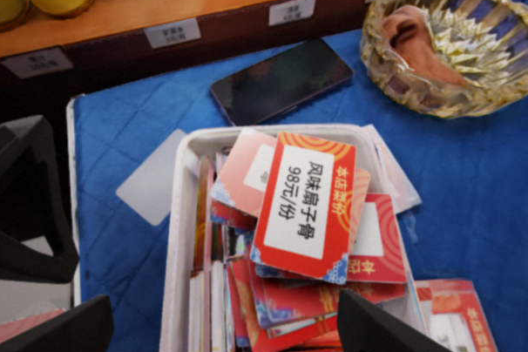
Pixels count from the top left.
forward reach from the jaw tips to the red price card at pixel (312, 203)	3 inches
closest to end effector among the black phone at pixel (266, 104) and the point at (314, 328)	the point at (314, 328)
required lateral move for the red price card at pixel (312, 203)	right
